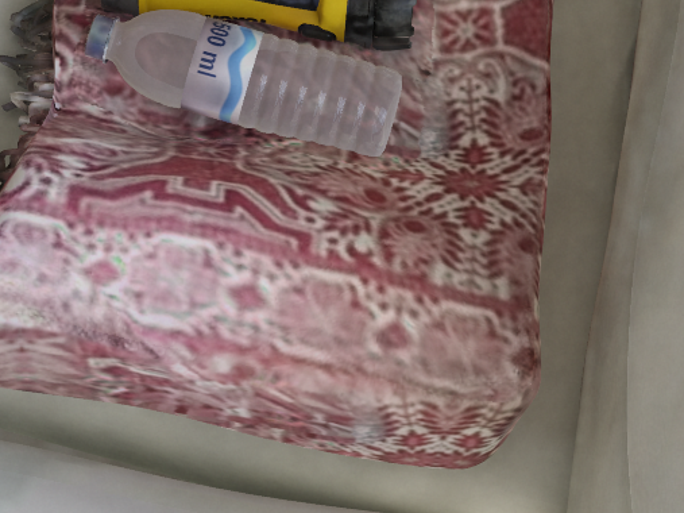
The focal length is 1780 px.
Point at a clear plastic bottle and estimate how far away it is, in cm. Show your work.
Location: (181, 74)
Opposite edges: (109, 39), (393, 119)
Size in pixels = sqrt((393 - 109)**2 + (119 - 39)**2) = 295 px
True size ~ 18.4 cm
Depth = focal length * true size / size in pixels = 1780 * 18.4 / 295 = 111.0 cm
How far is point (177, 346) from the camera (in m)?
1.01
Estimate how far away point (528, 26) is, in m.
1.19
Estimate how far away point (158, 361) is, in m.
1.01
